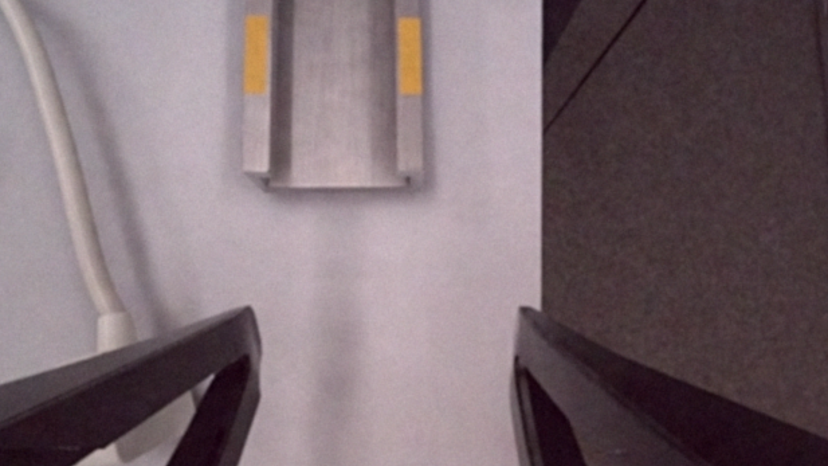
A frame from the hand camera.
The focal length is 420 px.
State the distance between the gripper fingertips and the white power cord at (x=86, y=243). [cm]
11.6 centimetres.
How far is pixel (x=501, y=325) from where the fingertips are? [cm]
8.3 centimetres.
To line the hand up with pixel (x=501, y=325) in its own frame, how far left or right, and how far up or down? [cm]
4.1 centimetres to the right, then 4.1 centimetres down.
